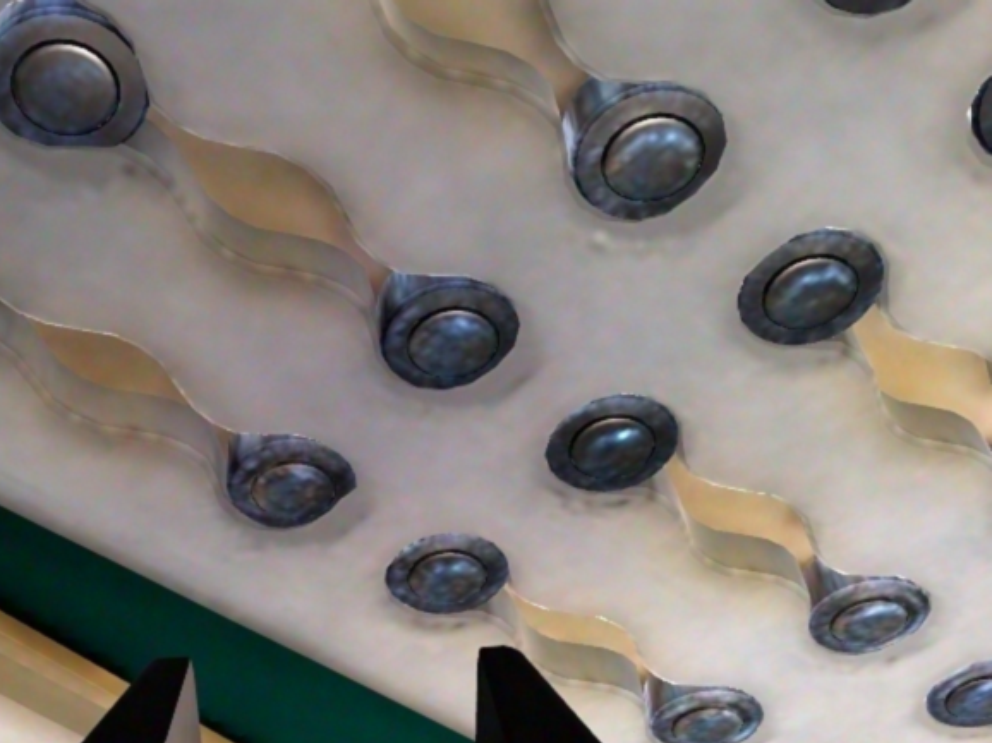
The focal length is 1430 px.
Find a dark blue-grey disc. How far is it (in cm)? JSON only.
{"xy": [90, 88], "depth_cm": 10.4}
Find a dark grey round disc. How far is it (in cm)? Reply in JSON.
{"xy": [629, 151], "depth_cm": 10.9}
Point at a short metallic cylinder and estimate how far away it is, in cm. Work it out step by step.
Location: (611, 457)
Edge pixels: (553, 473), (670, 414)
Span in pixels = √((670 − 553)² + (473 − 414)²) = 131 px
Physical span ≈ 1.2 cm
Depth = focal length × physical span / span in pixels = 1430 × 1.2 / 131 = 13.1 cm
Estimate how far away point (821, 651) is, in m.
0.15
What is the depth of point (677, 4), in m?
0.10
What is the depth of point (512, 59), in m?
0.11
